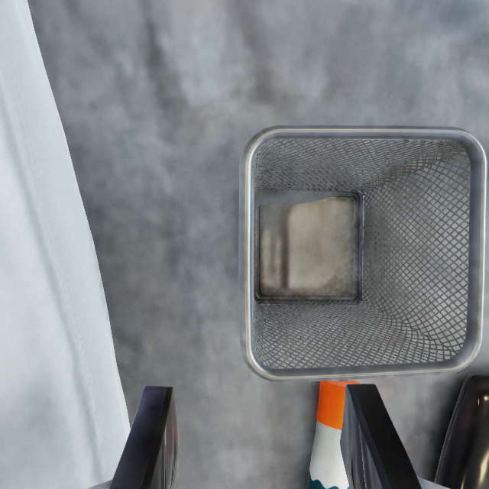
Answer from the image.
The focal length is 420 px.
Is the grey mesh cup at <280, 244> beyond where the jaws end up after a 70 millimeters advance along their pointing direction? Answer yes or no.
yes
Is the spot at <396, 309> beyond where the jaws end up after a 45 millimeters advance along their pointing direction? Answer yes or no.
yes
Is the spot at <98, 476> beyond where the jaws end up after a 29 millimeters advance along their pointing direction? Answer yes or no.
no
Is the spot at <34, 263> beyond where the jaws end up after a 40 millimeters advance along their pointing direction? Answer yes or no.
no
what in-plane offset gets the end effector aligned with the spot at <98, 476> in the wrist cam view
In millimeters, please.
left: 51, down: 40
Tell me whether the grey mesh cup at <280, 244> is left or right of the end effector.
right
